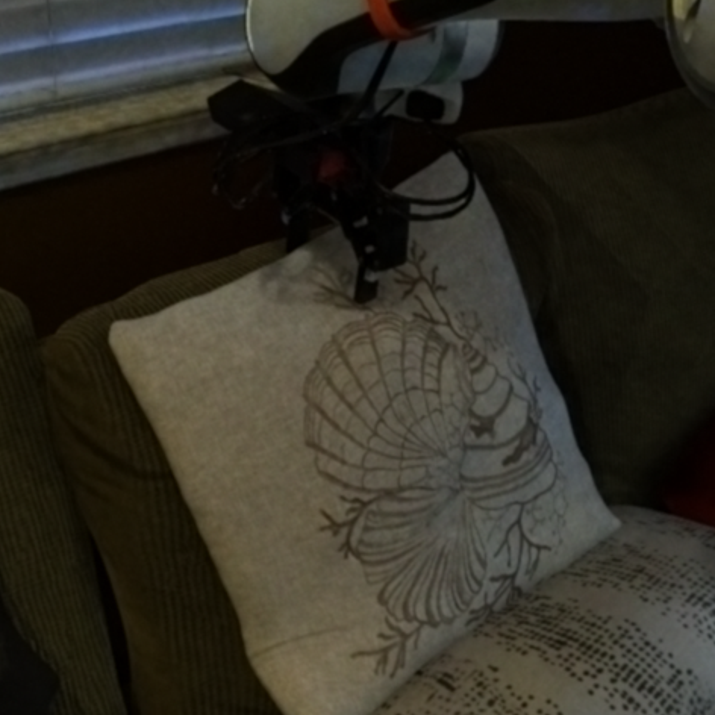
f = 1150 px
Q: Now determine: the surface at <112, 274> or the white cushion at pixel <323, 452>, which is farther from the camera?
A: The surface at <112, 274>.
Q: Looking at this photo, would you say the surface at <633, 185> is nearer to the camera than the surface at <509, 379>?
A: No.
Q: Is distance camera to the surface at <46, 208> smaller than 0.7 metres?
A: No.
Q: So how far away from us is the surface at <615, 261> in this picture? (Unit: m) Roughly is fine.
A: 1.3 metres.
